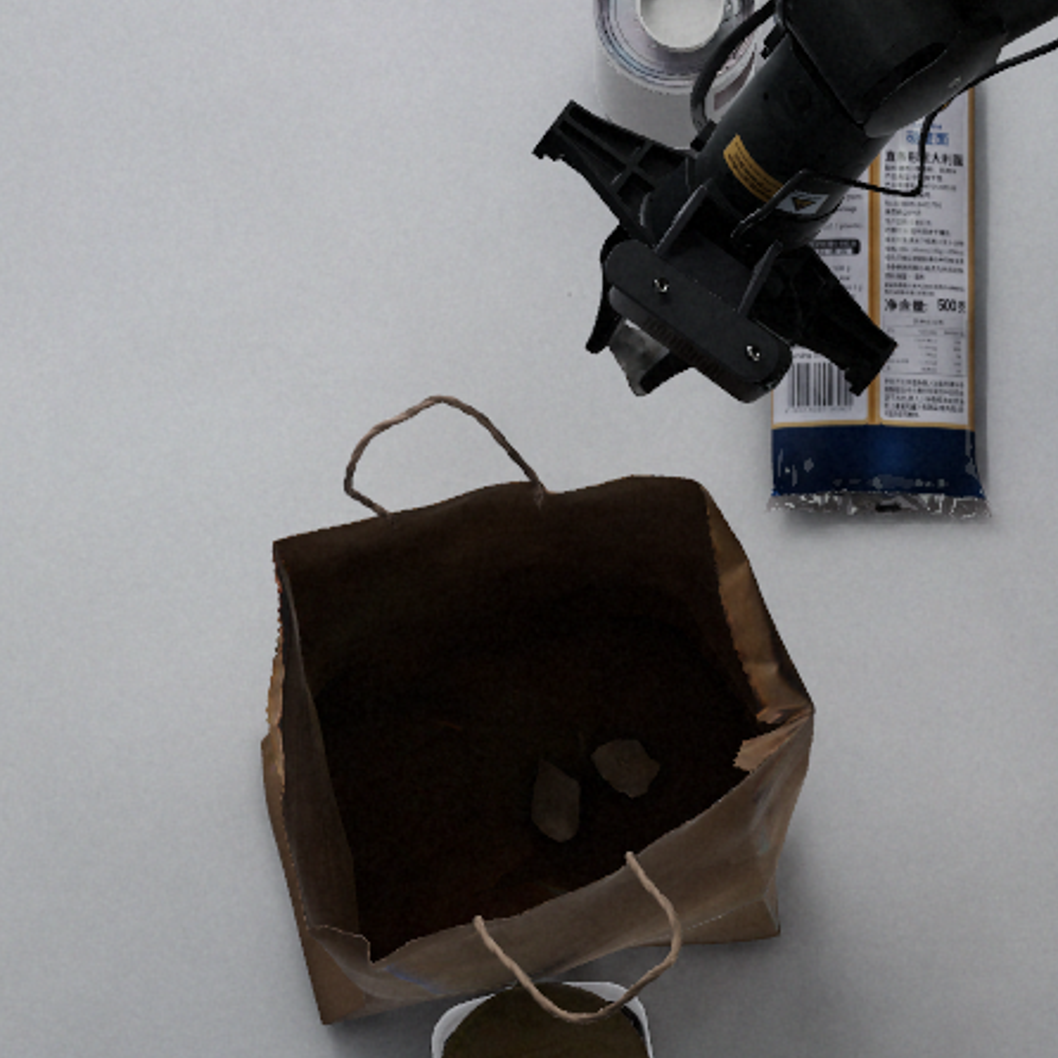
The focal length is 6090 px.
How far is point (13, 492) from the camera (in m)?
2.76
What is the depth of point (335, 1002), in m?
2.68
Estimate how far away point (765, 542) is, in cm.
274.3
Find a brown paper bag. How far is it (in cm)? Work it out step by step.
Pixel: (413, 888)
Edges: (265, 709), (815, 709)
Size in the image = 815 - 265 = 550 px
Actual size: about 22.6 cm
Depth = focal length * actual size / size in the image = 6090 * 22.6 / 550 = 250.2 cm
